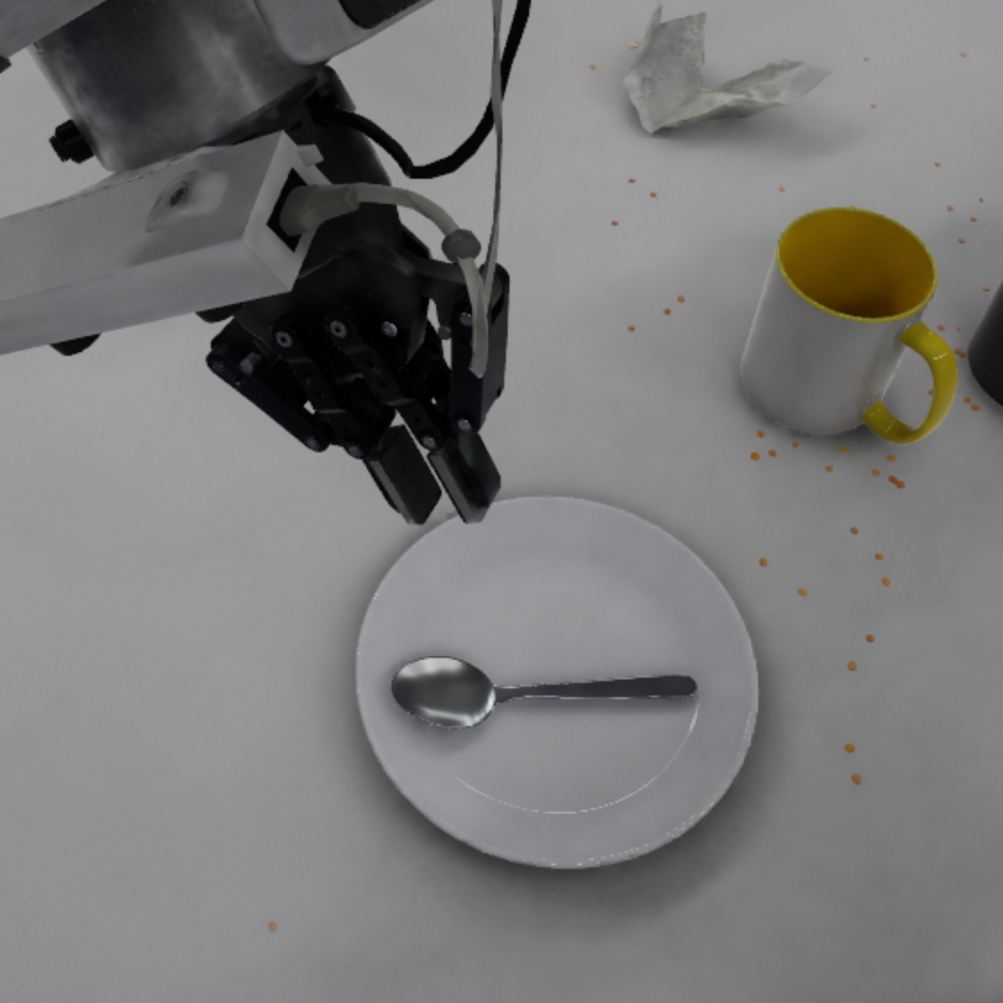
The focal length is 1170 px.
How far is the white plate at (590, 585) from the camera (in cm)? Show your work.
Real size ~ 18.8 cm
Edges: (356, 682), (757, 682)
Size in the image = 757 - 356 = 401 px
Distance = focal length * real size / size in the image = 1170 * 18.8 / 401 = 54.9 cm
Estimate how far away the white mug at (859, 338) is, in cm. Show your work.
Real size ~ 11.8 cm
Edges: (830, 434), (896, 221)
Size in the image = sqrt((896 - 830)**2 + (434 - 221)**2) = 223 px
Distance = focal length * real size / size in the image = 1170 * 11.8 / 223 = 61.9 cm
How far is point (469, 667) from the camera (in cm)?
56.0
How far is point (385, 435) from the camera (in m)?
0.466
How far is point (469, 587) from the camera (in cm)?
59.1
